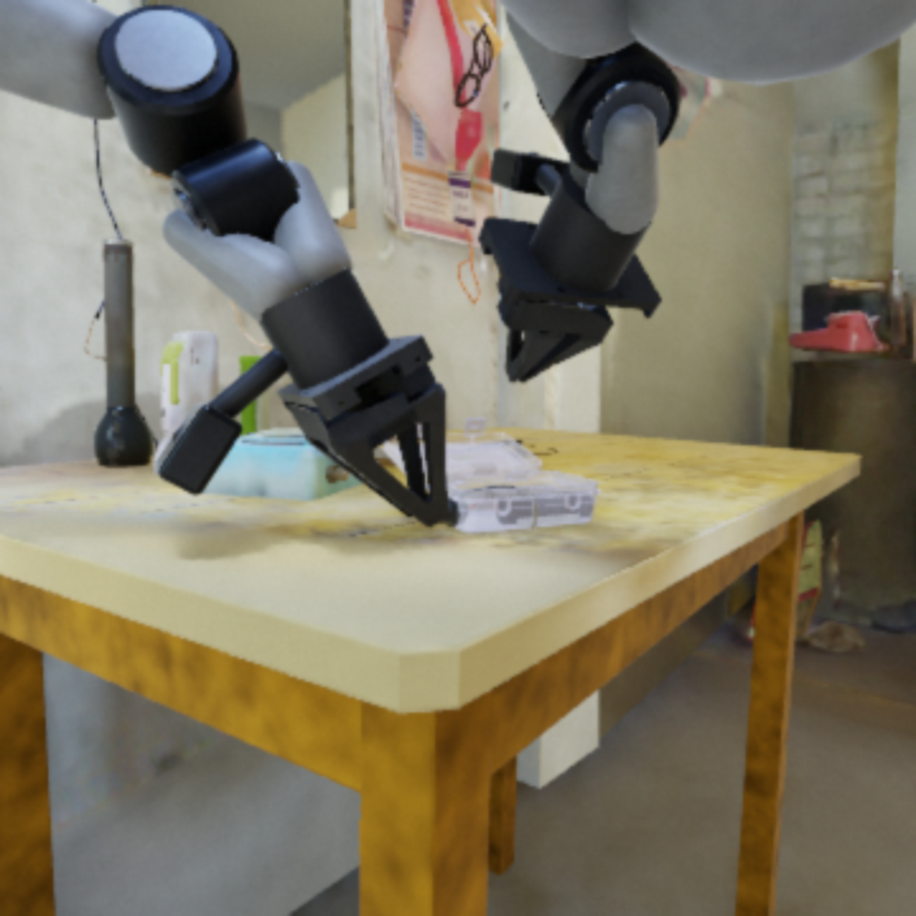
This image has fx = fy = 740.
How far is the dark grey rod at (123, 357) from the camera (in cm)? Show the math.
True size ≈ 18.6 cm
Edges: (123, 262), (123, 467)
Size in pixels = 467 − 262 = 205 px
Depth = focal length × true size ÷ size in pixels = 740 × 18.6 ÷ 205 = 67.1 cm
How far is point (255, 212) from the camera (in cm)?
37.9
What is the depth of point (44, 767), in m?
0.605
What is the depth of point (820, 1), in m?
0.104
